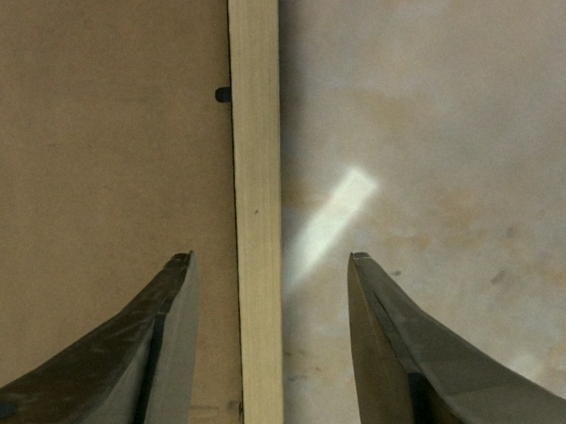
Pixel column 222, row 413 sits 0.249 meters from the camera.
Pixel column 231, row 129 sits 0.213 meters from the camera.
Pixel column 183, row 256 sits 0.143 meters from the camera.
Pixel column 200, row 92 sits 0.208 meters from the camera.
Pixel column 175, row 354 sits 0.119 meters from the camera.
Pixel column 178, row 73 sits 0.206 meters from the camera.
